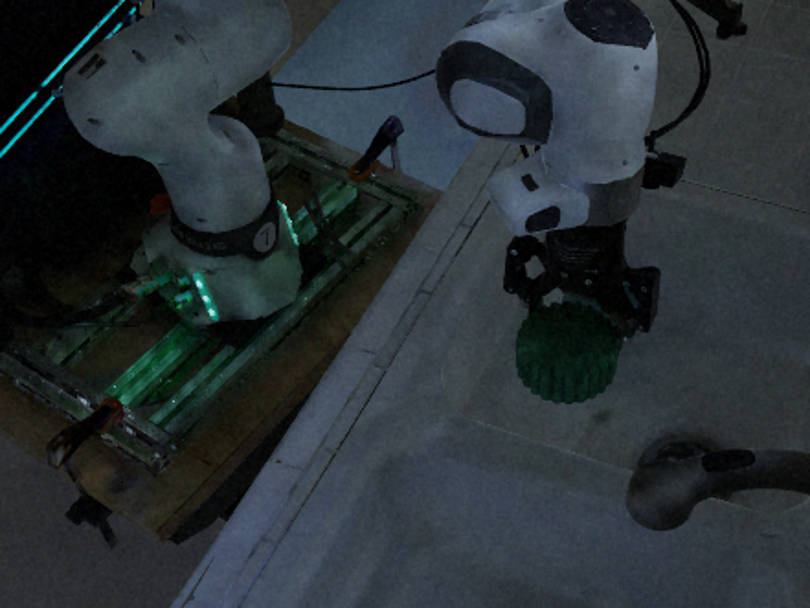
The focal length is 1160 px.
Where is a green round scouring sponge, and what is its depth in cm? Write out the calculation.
Location: (564, 331)
Edge pixels: (516, 352), (618, 352)
Size in the image = 618 − 516 = 102 px
Actual size ≈ 9.5 cm
Depth = focal length × actual size / size in the image = 1160 × 9.5 / 102 = 108.0 cm
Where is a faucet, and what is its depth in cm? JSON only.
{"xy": [702, 476], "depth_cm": 86.2}
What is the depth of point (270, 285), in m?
1.378
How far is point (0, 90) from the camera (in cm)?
136.8
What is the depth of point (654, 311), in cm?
106.4
